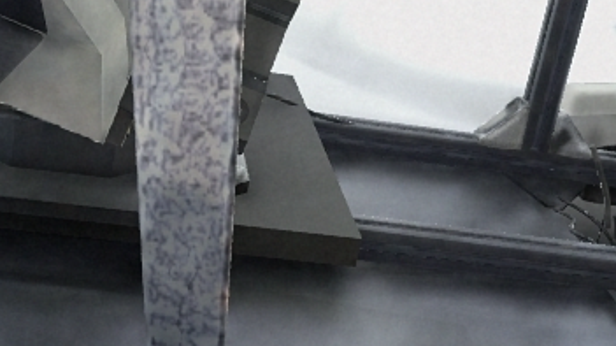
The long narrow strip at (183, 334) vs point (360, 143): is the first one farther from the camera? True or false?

false

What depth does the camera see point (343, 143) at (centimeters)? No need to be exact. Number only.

88

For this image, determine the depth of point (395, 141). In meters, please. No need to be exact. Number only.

0.89

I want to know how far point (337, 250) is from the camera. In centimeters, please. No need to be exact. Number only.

68

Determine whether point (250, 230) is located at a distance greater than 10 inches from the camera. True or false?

true

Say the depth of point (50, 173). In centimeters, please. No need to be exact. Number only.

66

